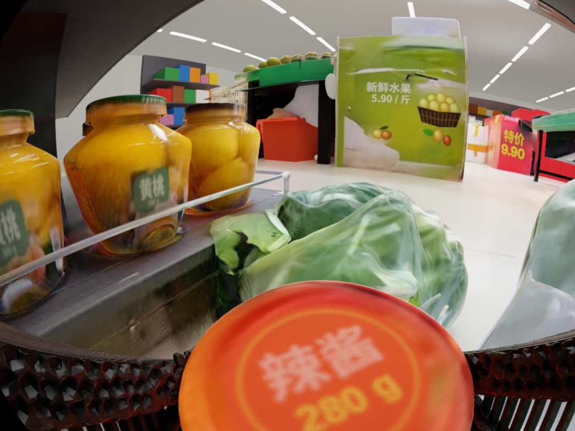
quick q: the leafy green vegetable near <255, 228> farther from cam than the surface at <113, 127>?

yes

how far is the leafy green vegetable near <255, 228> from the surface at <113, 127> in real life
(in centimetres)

approximately 17 cm

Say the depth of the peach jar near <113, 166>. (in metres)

approximately 0.15 m

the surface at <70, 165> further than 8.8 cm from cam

yes

